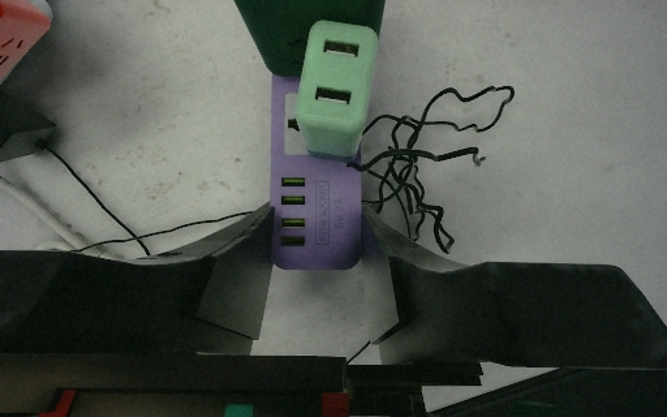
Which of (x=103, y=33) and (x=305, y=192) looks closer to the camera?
(x=305, y=192)

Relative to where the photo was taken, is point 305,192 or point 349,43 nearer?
point 349,43

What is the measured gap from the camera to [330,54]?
9.0cm

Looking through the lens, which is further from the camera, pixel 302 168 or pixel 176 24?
pixel 176 24

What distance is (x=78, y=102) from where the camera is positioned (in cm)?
19.2

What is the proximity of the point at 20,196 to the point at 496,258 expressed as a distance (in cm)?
35.5

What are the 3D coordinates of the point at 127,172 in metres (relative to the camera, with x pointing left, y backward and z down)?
(0.158, -0.191, -0.027)

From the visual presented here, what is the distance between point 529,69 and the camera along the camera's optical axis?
6.73 inches

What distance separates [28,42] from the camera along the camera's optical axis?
16.6 cm

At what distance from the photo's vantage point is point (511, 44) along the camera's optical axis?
0.562 feet

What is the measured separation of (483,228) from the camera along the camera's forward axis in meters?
0.175

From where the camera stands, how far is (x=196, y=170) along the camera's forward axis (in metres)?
0.187

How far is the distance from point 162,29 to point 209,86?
2.22 inches

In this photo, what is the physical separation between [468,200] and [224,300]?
166mm

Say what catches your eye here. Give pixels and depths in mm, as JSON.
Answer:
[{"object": "white power strip cable", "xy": [21, 196], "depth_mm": 188}, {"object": "light green plug adapter", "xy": [323, 116], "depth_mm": 88}]

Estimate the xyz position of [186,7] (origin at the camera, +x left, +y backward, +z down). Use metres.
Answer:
(0.109, -0.185, -0.150)

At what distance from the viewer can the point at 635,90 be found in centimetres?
16.7

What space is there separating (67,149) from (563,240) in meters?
0.373
